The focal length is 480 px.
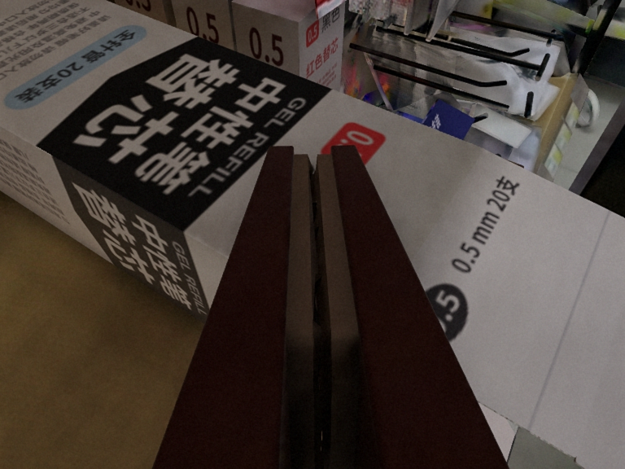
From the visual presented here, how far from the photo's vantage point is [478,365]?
78mm

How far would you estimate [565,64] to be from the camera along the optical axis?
111.9 centimetres

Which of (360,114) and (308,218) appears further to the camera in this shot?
(360,114)

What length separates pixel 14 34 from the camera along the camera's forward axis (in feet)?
0.449

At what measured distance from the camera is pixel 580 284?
89 mm

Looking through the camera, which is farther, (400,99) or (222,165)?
(400,99)

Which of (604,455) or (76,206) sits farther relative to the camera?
(76,206)

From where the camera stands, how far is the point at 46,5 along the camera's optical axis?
5.78 inches

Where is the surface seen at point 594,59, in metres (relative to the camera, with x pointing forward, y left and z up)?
(1.152, -0.671, 0.415)

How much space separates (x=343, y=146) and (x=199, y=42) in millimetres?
86

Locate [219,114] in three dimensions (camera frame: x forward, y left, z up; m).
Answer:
(0.115, 0.022, 0.029)

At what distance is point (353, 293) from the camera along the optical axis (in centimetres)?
3.8

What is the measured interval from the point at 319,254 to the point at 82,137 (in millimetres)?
86

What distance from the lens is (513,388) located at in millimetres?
76

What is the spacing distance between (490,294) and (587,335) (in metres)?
0.017

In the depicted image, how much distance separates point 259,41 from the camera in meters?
0.253

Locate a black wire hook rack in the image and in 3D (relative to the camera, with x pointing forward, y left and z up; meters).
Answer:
[501,57], at (0.523, -0.204, 0.191)
